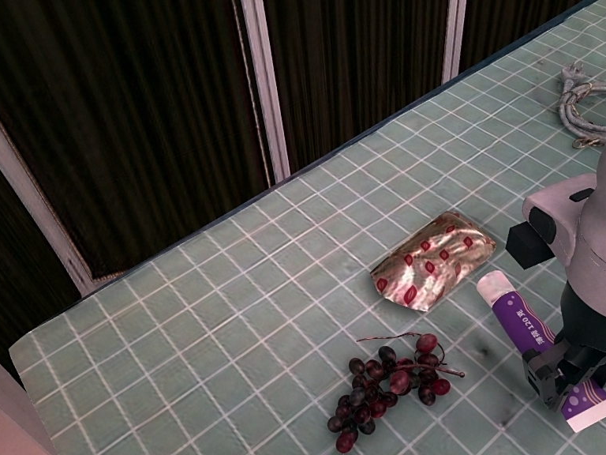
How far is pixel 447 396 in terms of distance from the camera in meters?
0.572

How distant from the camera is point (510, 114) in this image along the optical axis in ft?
2.883

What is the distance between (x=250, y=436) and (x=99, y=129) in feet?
2.530

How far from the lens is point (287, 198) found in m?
0.798

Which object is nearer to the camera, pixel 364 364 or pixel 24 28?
pixel 364 364

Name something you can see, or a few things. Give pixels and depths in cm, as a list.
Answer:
- gray coiled power cord [570, 77]: 90.1 cm
- shiny patterned package [425, 281]: 63.8 cm

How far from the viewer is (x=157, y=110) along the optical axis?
1132 millimetres

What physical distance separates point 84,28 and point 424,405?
83.2 cm

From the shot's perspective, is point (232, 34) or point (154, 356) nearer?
point (154, 356)

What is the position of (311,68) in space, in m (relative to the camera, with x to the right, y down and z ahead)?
(0.018, -0.334, 1.182)

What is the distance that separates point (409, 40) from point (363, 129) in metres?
0.231

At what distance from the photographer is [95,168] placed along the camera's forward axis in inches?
46.71

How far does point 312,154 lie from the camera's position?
133.5 centimetres

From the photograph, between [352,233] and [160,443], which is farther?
[352,233]

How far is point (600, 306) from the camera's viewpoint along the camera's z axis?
1.195 ft

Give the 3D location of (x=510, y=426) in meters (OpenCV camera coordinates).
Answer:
(0.204, 0.196, 0.543)

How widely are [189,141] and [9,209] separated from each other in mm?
364

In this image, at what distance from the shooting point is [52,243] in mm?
1273
